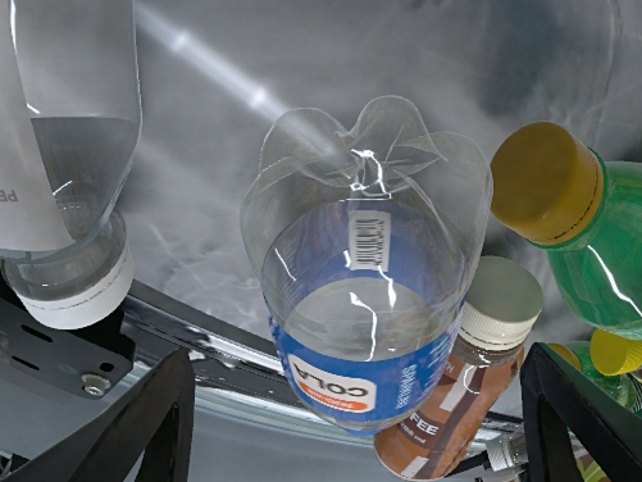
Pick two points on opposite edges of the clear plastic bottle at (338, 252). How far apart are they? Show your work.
True span ≈ 4.9 cm
Endpoints: (239, 224), (467, 290)
Span in pixels = √((467 - 239)² + (290 - 224)²) = 237 px
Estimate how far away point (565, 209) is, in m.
0.087
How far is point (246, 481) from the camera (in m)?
0.385
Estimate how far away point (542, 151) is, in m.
0.093
